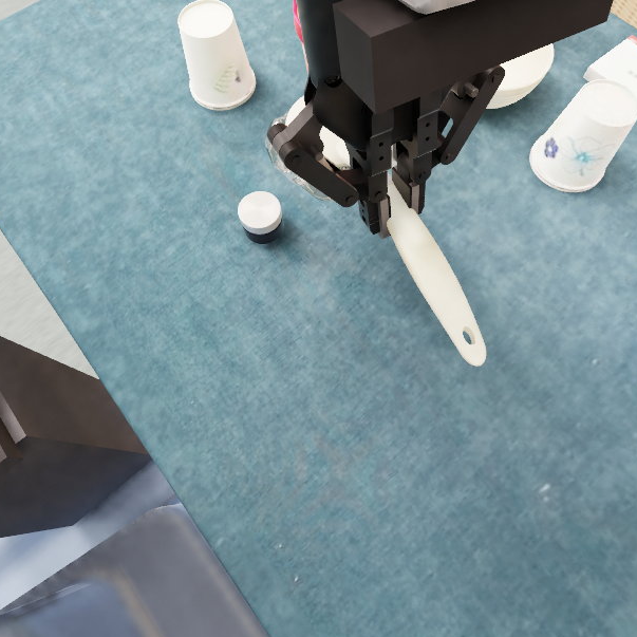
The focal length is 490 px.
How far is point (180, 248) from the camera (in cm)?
47.7
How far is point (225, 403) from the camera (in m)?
0.418
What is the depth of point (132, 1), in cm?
61.8
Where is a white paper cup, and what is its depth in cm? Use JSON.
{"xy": [588, 149], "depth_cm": 44.7}
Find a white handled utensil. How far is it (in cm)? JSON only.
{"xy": [412, 242], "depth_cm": 29.5}
